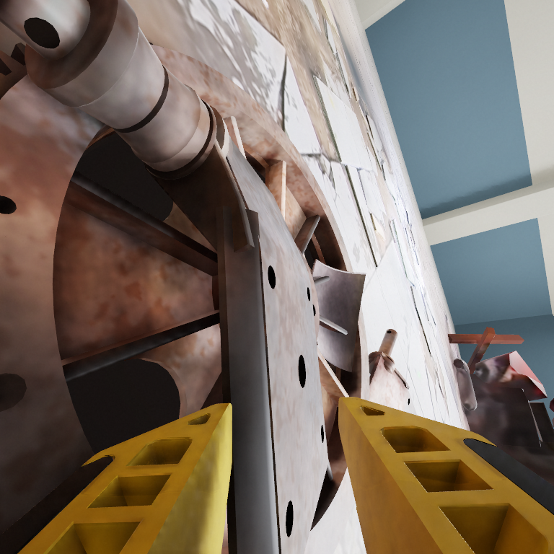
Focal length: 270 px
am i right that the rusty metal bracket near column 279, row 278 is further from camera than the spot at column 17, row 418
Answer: yes
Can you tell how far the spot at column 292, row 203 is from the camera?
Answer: approx. 27.1 cm
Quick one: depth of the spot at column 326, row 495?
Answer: approx. 17.2 cm
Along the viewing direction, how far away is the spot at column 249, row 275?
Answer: approx. 10.1 cm
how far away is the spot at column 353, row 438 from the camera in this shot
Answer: approx. 7.3 cm
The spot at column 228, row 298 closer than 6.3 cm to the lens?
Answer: no
